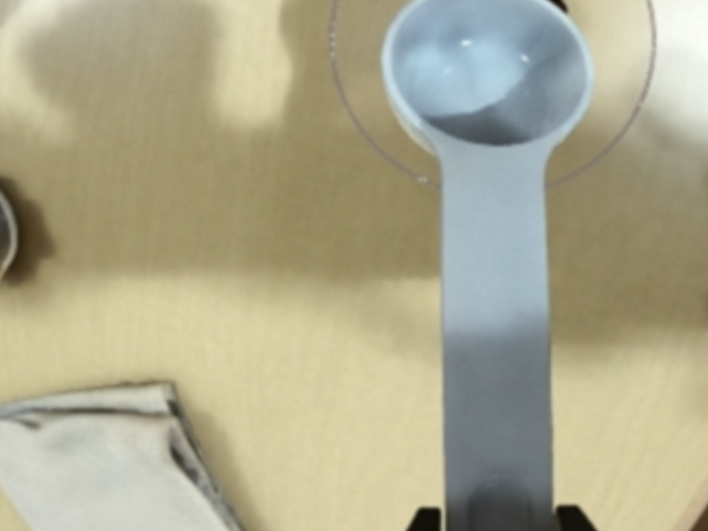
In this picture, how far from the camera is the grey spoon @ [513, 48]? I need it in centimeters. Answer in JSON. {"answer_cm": 13.8}
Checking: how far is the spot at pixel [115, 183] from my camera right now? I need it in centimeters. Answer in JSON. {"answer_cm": 27.1}
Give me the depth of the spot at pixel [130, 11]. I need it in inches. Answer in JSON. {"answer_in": 9.3}
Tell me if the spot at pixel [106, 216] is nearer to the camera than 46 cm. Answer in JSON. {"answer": true}
